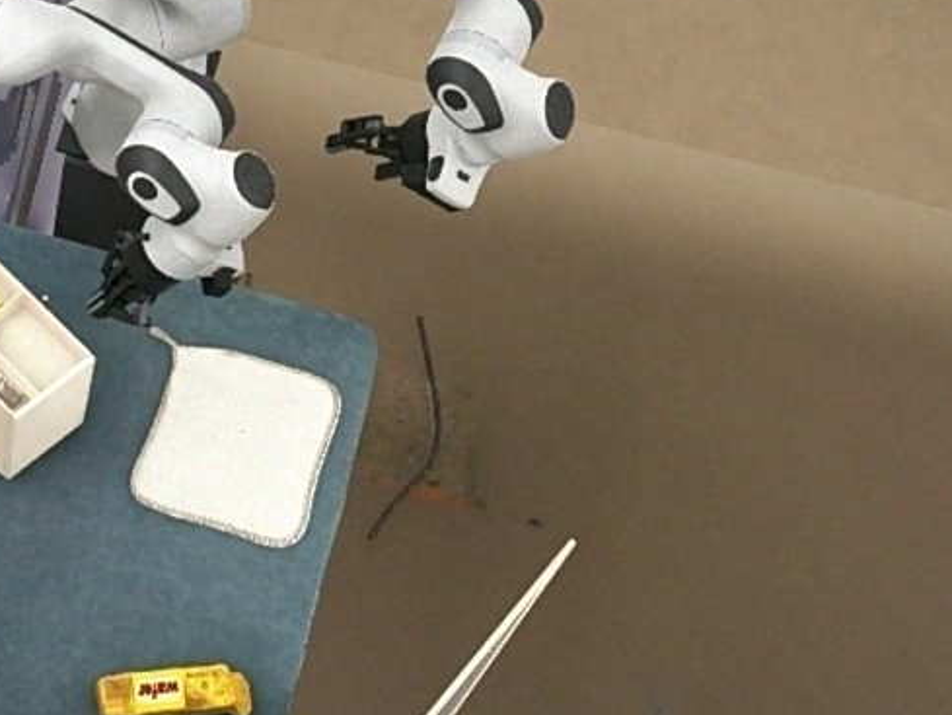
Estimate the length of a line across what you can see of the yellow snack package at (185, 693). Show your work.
Physical span ≈ 18.9 cm
Edge pixels: (97, 698), (248, 691)
Apparent span = √((248 − 97)² + (698 − 691)²) = 151 px
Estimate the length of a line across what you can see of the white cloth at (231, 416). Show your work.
Physical span ≈ 23.6 cm
Edge pixels: (200, 523), (250, 354)
Apparent span = √((250 − 200)² + (523 − 354)²) = 176 px
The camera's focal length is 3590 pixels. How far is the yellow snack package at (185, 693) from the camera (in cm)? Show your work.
Distance = focal length × physical span / apparent span = 3590 × 18.9 / 151 = 449.3 cm
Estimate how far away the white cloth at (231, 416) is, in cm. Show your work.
Distance = focal length × physical span / apparent span = 3590 × 23.6 / 176 = 481.4 cm
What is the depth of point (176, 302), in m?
4.64
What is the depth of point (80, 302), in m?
4.63
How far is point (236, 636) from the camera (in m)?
4.50
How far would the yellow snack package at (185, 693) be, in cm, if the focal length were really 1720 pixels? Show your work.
Distance = focal length × physical span / apparent span = 1720 × 18.9 / 151 = 215.3 cm
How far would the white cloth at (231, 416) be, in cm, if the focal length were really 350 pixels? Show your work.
Distance = focal length × physical span / apparent span = 350 × 23.6 / 176 = 46.9 cm
